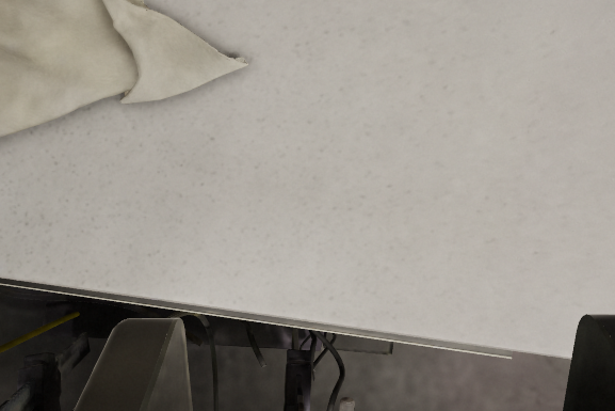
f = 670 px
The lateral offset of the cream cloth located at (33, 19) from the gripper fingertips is 184 mm left.
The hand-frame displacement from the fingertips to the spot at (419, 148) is 58 mm right, 103 mm down and 367 mm forward.
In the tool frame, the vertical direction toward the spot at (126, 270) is down.
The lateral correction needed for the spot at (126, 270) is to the left.
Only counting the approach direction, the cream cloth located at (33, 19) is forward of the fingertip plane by 362 mm.
